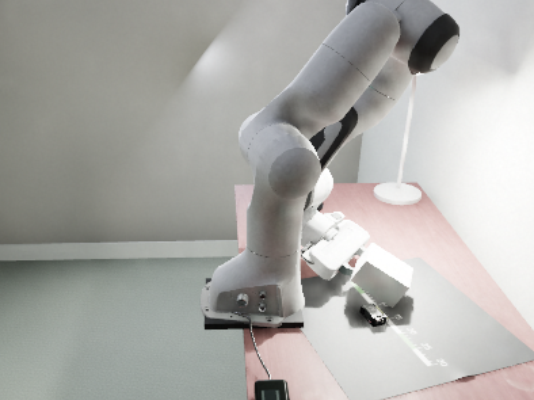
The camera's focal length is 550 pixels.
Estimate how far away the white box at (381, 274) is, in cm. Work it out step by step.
Physical span ≈ 13.0 cm
Edges: (358, 259), (407, 291)
Apparent span = √((407 − 358)² + (291 − 259)²) = 59 px
Depth = focal length × physical span ÷ apparent span = 550 × 13.0 ÷ 59 = 121.2 cm
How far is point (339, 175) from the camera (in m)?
2.66
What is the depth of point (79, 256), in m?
2.84
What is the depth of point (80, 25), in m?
2.29
